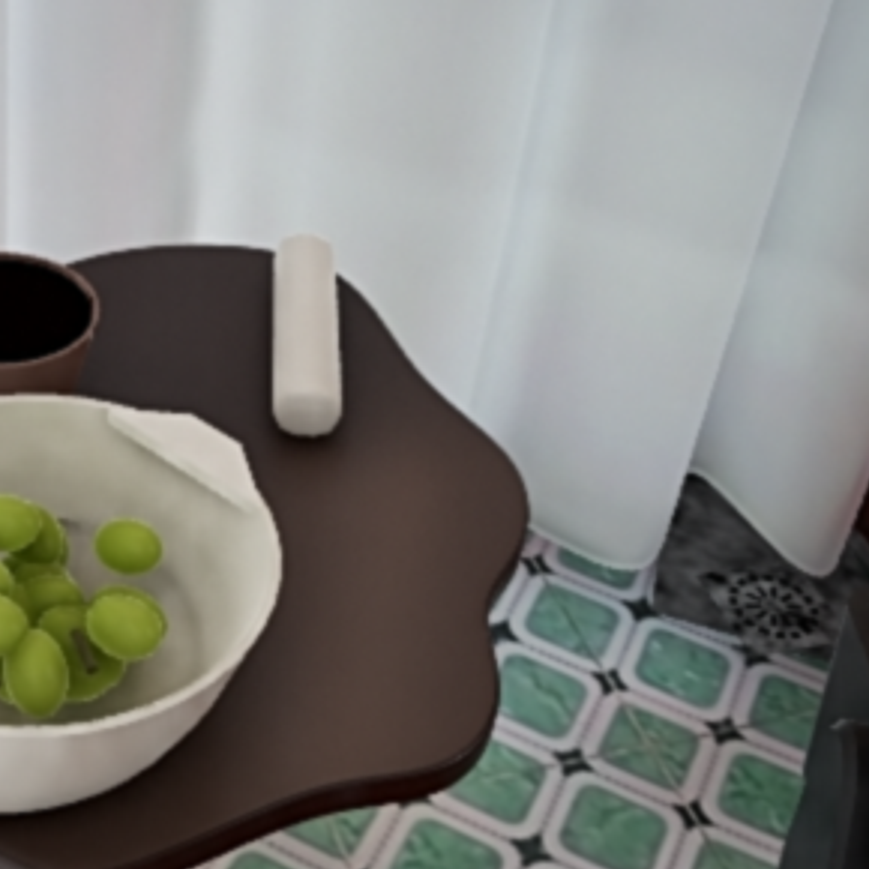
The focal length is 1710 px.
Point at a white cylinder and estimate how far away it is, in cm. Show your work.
Position in the image: (313, 337)
Opposite edges: (273, 335), (338, 335)
Size in the image = 338 - 273 = 65 px
Real size: about 3.0 cm
Distance = focal length * real size / size in the image = 1710 * 3.0 / 65 = 78.9 cm
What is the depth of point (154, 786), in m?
0.598
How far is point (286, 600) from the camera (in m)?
0.679
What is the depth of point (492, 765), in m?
1.444
